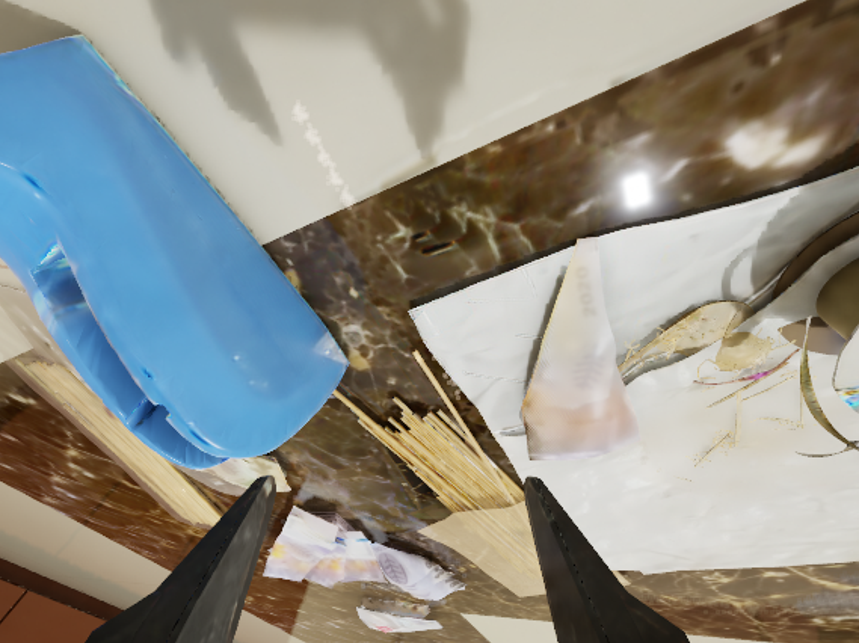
Input: Please state the horizontal and vertical adjustment that aligns the gripper's axis with the blue tape dispenser at [20, 121].
(a) left: 0.14 m, then down: 0.07 m
(b) right: 0.14 m, then up: 0.07 m
(c) right: 0.14 m, then down: 0.07 m
(d) left: 0.14 m, then up: 0.07 m
Output: d
Input: What's the spacing between the jaw tips and the spot at pixel [299, 91]?
(a) 0.08 m
(b) 0.15 m
Output: b
Input: Q: how far are the fingertips from the spot at pixel [583, 462]?
(a) 0.78 m
(b) 0.41 m
(c) 0.21 m
(d) 0.11 m
Output: c
